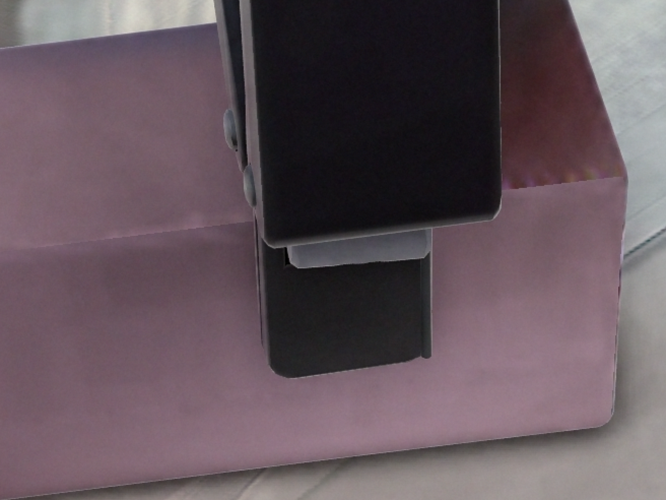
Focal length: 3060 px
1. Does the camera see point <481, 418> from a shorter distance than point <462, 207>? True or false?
false
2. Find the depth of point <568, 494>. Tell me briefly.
About 444 mm.
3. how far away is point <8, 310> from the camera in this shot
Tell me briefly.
Roughly 417 mm from the viewpoint.
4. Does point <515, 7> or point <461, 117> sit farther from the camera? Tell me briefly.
It's point <515, 7>.
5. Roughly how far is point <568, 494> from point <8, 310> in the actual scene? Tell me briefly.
87 mm or so.
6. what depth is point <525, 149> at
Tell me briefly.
I'd say 422 mm.
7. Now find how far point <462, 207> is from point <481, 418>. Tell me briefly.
Around 106 mm, point to point.
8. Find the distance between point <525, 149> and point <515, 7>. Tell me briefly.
Straight line: 32 mm.
